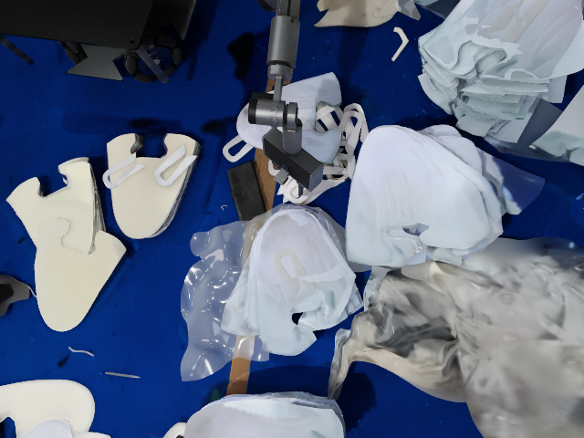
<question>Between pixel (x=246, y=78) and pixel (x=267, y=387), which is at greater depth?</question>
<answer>pixel (x=246, y=78)</answer>
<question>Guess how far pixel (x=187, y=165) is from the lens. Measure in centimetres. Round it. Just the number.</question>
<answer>130</answer>
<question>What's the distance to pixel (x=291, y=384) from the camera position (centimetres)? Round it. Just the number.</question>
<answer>116</answer>
